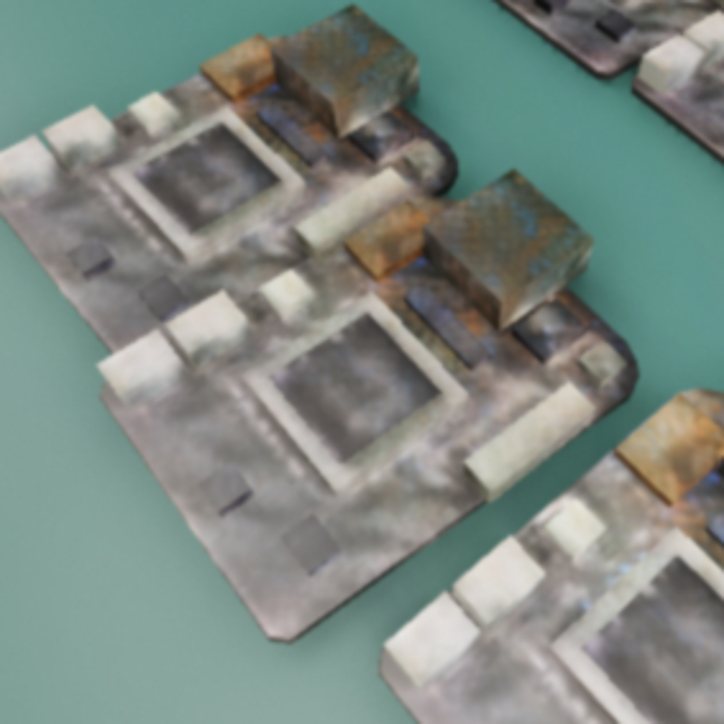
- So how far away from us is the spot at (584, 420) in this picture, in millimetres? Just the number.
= 87
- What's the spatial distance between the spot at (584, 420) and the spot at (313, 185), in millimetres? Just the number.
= 49
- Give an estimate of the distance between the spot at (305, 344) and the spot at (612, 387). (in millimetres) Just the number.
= 35
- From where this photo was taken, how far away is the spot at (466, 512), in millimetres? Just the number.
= 86
